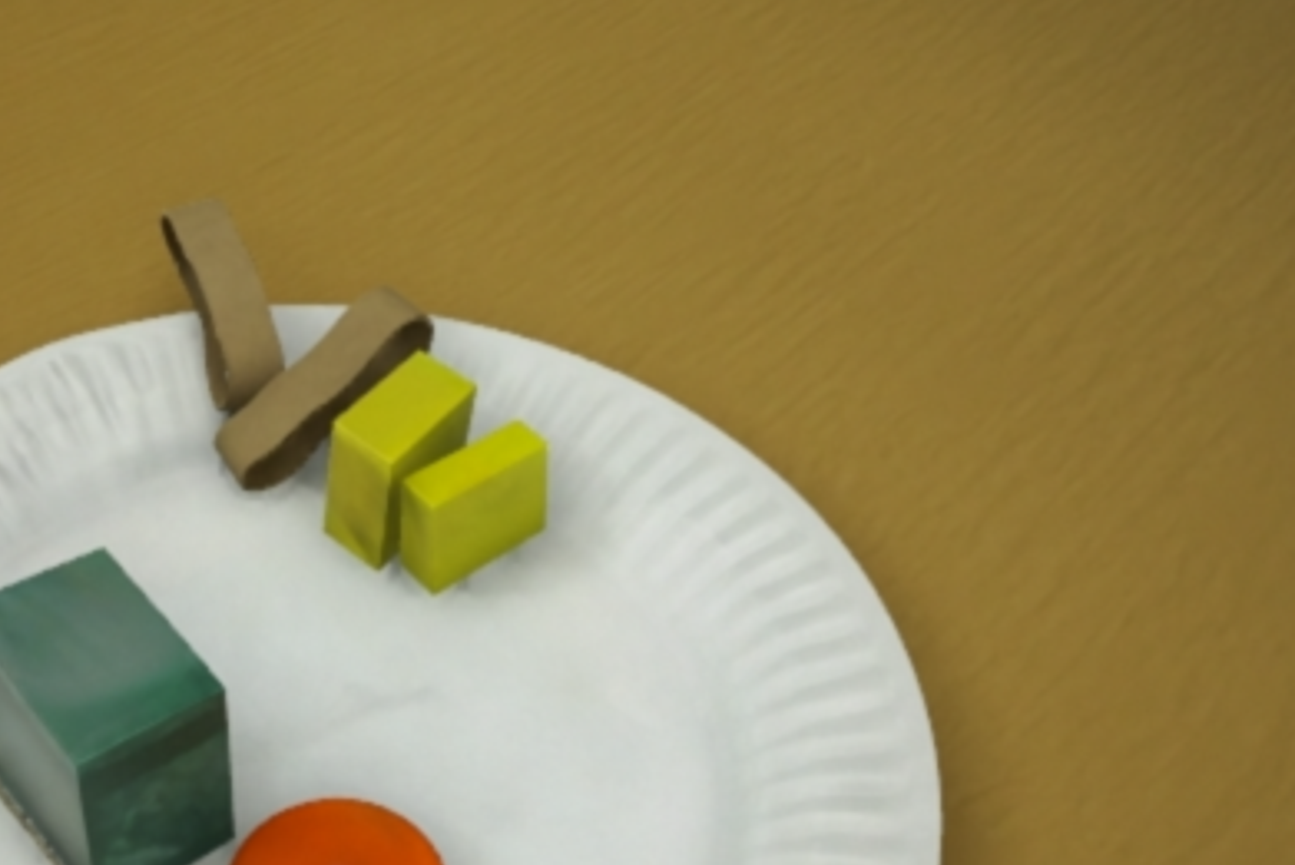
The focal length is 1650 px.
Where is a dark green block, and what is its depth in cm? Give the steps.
Position in the image: (57, 664)
Edges: (3, 587), (204, 858)
Size in pixels = √((204 − 3)² + (858 − 587)²) = 337 px
Actual size ≈ 5.7 cm
Distance = focal length × actual size / size in pixels = 1650 × 5.7 / 337 = 27.9 cm
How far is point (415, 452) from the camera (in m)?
0.32
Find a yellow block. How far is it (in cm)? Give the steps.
Position in the image: (425, 429)
Edges: (334, 539), (444, 364)
Size in pixels = √((444 − 334)² + (539 − 364)²) = 207 px
Actual size ≈ 4.2 cm
Distance = focal length × actual size / size in pixels = 1650 × 4.2 / 207 = 33.5 cm
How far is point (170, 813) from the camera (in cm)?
27.2
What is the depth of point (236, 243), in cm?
35.4
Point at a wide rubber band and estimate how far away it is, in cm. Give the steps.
Position in the image: (356, 352)
Edges: (231, 471), (413, 306)
Size in pixels = √((413 − 231)² + (471 − 306)²) = 246 px
Actual size ≈ 5.1 cm
Distance = focal length × actual size / size in pixels = 1650 × 5.1 / 246 = 34.2 cm
